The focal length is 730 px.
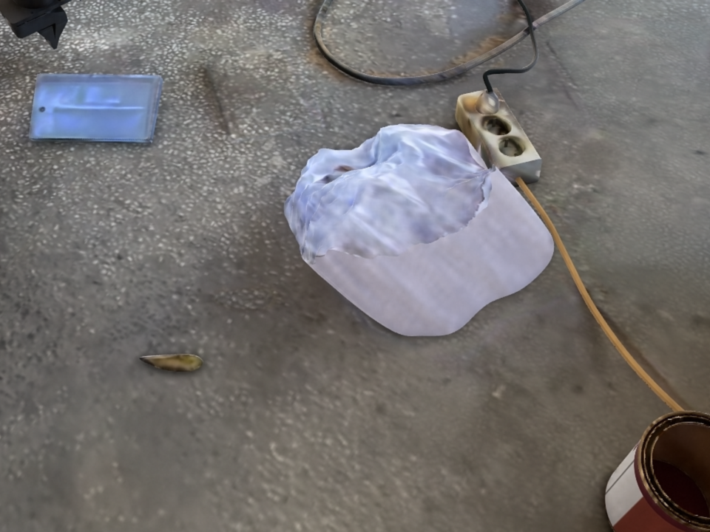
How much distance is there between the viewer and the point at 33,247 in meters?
0.955

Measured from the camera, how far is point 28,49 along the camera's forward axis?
1176mm

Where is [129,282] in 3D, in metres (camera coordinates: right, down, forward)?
(-0.283, 0.021, 0.920)

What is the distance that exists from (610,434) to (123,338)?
1.866 feet

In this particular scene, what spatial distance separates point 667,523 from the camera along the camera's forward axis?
62.9cm

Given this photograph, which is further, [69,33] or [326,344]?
[69,33]

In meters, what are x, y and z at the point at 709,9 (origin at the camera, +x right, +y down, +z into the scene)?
(0.594, -0.430, 1.204)

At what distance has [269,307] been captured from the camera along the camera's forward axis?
892 mm

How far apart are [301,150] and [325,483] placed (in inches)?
18.88

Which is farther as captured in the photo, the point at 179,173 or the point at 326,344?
the point at 179,173

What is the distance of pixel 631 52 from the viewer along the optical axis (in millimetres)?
1141

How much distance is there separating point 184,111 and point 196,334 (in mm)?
384

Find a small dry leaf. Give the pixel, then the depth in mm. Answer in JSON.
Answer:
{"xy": [163, 364], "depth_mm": 846}

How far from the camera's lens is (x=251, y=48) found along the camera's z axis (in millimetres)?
1166

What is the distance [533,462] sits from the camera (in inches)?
30.27

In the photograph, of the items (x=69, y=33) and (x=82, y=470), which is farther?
(x=69, y=33)

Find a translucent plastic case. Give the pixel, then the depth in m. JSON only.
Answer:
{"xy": [104, 104], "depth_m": 1.062}

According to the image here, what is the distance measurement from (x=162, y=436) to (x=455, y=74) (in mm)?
674

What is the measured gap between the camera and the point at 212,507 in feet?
2.487

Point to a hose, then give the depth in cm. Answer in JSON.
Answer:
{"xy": [416, 80], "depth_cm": 110.0}
